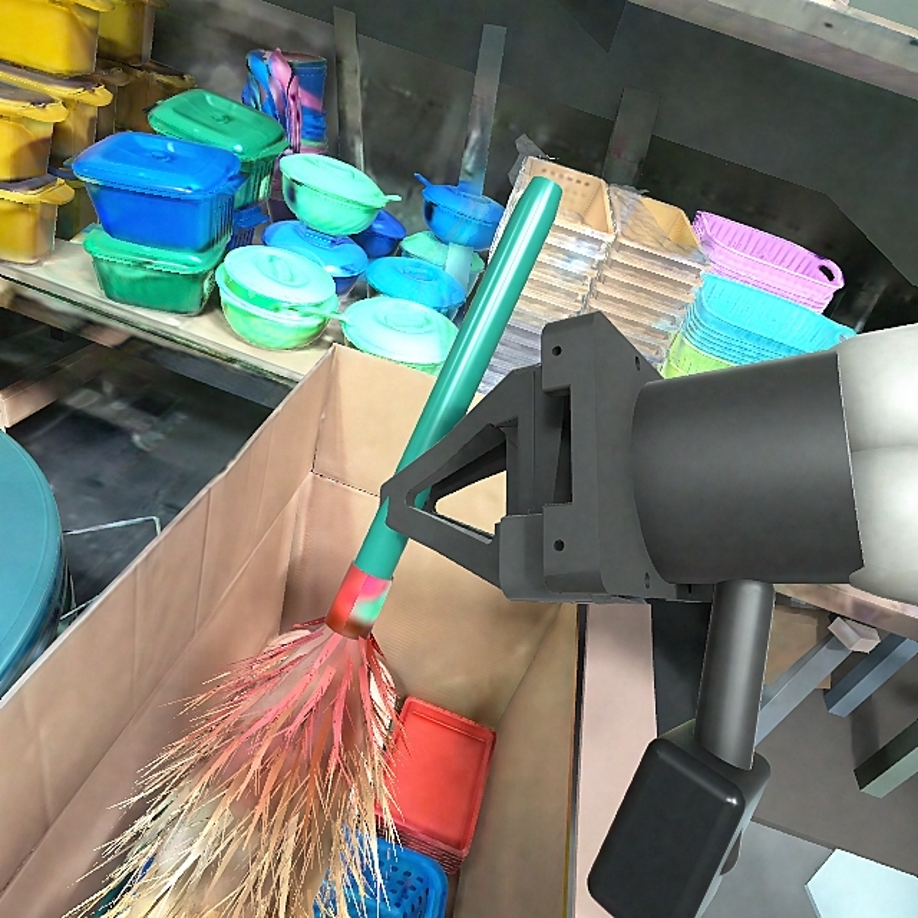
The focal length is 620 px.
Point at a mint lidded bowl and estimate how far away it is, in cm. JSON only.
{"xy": [385, 333], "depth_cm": 94.7}
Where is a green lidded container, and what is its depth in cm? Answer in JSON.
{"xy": [174, 260], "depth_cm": 92.7}
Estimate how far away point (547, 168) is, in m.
1.018
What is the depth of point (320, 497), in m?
0.970
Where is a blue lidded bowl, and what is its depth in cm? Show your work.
Location: (428, 290)
Edge pixels: (367, 267), (464, 295)
Size in the image = sqrt((464 - 367)^2 + (295 - 267)^2) = 101 px
Real size: about 18.5 cm
Depth = focal length * real size / size in the image = 620 * 18.5 / 101 = 113.6 cm
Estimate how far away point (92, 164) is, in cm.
86.3
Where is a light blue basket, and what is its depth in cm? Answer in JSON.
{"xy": [816, 337], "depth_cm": 93.9}
